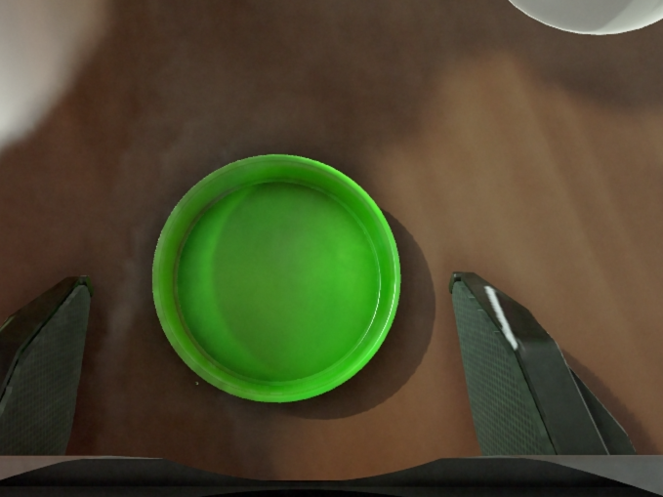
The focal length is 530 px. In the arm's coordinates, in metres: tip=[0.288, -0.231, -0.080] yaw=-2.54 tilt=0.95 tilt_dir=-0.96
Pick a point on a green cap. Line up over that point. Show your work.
Green cap: at (273, 269)
Going straight down, the gripper lands at: (274, 289)
Error right in the picture ≈ 0.000 m
Error up in the picture ≈ 0.005 m
Picture right, in the arm's axes = (cos(yaw), sin(yaw)) = (cos(-2.54), sin(-2.54)) = (-0.824, -0.566)
Picture up, in the arm's axes = (-sin(yaw), cos(yaw)) = (0.566, -0.824)
Move = error right × picture right + error up × picture up = 0.000 × (-0.824, -0.566) + 0.005 × (0.566, -0.824) = (0.003, -0.004) m
Target = tip + move = (0.288, -0.231) + (0.003, -0.004) = (0.291, -0.235) m
Length of the move = √(0.003² + (-0.004)²) = 0.005 m
Already lined up (within 0.02 m)? 0.005 < 0.02, so yes
